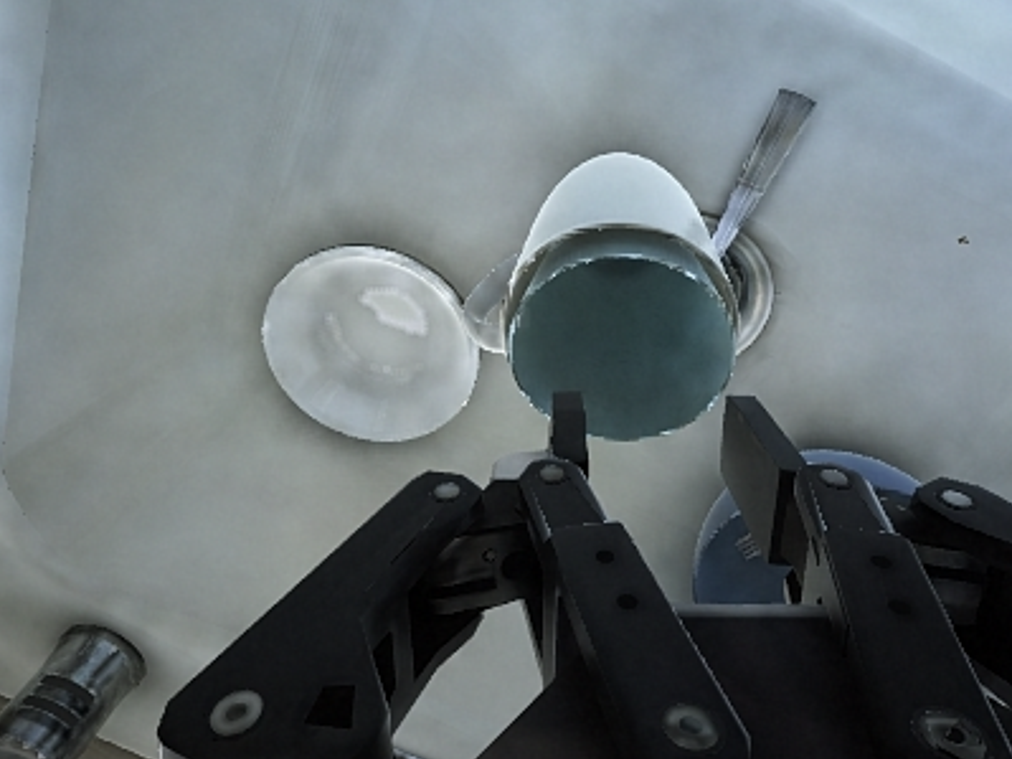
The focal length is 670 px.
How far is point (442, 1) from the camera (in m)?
0.368
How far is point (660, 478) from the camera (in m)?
0.479
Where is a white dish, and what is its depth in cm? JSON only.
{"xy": [369, 308], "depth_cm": 44.5}
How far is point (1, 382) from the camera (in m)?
0.277
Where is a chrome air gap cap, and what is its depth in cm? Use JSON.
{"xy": [31, 722], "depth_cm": 29.3}
